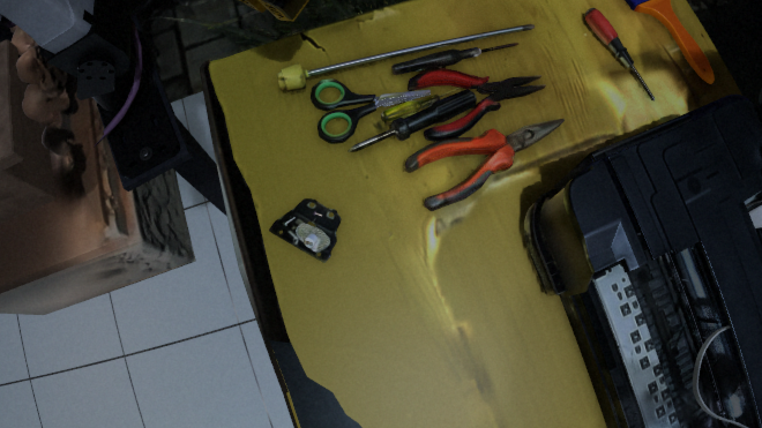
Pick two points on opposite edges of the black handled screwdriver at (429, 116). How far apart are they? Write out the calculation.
Actual span ≈ 14.0 cm
Edge pixels: (349, 152), (475, 96)
Apparent span = √((475 − 349)² + (152 − 96)²) = 138 px
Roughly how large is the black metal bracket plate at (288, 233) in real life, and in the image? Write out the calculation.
Actual span ≈ 5.5 cm
Edge pixels: (287, 212), (337, 241)
Apparent span = √((337 − 287)² + (241 − 212)²) = 58 px
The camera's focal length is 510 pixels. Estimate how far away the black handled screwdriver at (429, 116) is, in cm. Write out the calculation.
Depth = focal length × actual span ÷ apparent span = 510 × 14.0 ÷ 138 = 51.7 cm
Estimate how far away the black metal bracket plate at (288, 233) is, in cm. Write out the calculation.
Depth = focal length × actual span ÷ apparent span = 510 × 5.5 ÷ 58 = 48.4 cm
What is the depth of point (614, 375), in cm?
38.6
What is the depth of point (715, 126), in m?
0.384
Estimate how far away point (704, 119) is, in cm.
38.7
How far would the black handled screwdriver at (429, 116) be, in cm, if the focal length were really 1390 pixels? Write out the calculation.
Depth = focal length × actual span ÷ apparent span = 1390 × 14.0 ÷ 138 = 141.0 cm
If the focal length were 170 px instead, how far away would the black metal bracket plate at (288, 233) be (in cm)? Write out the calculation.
Depth = focal length × actual span ÷ apparent span = 170 × 5.5 ÷ 58 = 16.1 cm
